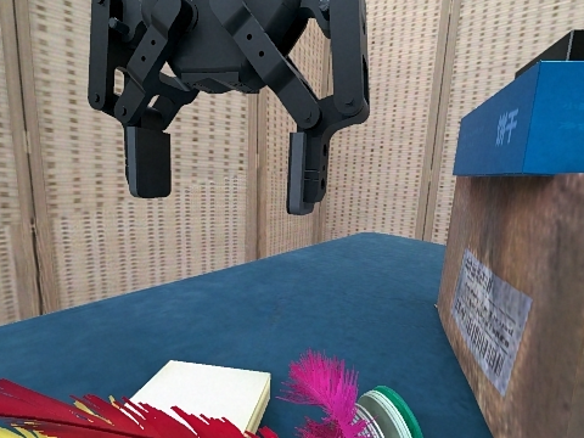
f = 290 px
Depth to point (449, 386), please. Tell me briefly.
Seen from the camera, point (449, 386) lies at a depth of 0.200 m.
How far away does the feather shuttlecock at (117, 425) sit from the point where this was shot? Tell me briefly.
The camera is separated from the feather shuttlecock at (117, 425) by 0.090 m.
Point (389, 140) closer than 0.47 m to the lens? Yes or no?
No.
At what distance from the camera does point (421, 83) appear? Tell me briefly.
Seen from the camera, point (421, 83) lies at a depth of 1.043 m.
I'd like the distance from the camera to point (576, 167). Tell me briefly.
The camera sees point (576, 167) at a depth of 0.122 m.
